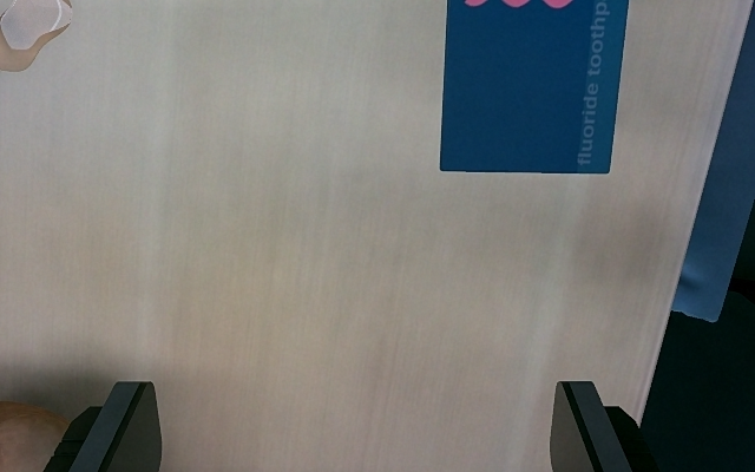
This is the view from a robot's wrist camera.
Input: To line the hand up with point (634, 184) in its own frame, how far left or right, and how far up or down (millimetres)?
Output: right by 121, down by 19
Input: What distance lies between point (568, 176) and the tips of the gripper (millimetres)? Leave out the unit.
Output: 212
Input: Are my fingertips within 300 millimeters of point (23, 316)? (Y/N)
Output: Y
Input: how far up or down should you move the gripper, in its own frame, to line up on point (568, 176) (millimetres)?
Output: down by 15
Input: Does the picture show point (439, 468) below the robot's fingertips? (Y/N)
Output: Y
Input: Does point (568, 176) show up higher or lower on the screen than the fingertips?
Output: higher
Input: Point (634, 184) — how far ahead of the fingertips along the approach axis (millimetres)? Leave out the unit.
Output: 191
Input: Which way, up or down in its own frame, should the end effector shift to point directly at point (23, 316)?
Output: down
